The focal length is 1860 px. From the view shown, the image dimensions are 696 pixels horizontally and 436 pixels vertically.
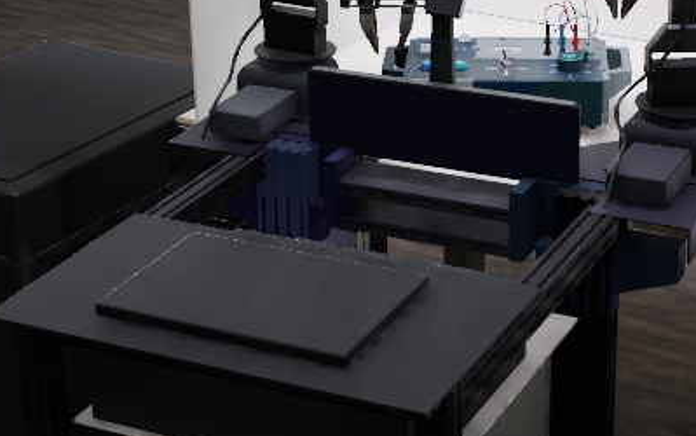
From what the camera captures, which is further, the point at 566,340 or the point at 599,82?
the point at 599,82

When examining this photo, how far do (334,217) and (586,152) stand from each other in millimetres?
360

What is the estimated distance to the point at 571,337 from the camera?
2.509 metres

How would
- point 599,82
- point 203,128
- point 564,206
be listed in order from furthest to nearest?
1. point 599,82
2. point 203,128
3. point 564,206

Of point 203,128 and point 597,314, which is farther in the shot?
point 203,128

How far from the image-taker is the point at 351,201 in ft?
8.590

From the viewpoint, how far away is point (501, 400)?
227.1cm

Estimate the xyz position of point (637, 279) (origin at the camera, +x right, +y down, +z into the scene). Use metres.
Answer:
(0.377, 0.081, 2.429)

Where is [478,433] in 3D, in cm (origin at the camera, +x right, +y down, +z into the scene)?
(15.4, 25.3, 220.0)

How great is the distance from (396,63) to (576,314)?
2.391 feet

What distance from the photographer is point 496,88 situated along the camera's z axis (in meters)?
2.898

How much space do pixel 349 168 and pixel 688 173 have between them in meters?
0.468

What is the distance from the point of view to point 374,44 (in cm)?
301.5

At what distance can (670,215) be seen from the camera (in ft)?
7.729

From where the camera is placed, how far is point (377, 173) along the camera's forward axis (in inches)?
101.89

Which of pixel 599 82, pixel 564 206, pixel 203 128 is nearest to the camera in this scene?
pixel 564 206

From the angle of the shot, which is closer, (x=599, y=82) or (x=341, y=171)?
(x=341, y=171)

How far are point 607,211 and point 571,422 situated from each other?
0.346m

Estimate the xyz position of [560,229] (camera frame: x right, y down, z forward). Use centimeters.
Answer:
(28.0, 1.5, 245.5)

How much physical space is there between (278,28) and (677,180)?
0.660m

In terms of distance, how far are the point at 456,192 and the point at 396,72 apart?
0.479m

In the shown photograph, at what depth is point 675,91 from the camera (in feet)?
8.157

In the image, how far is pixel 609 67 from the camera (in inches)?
119.56
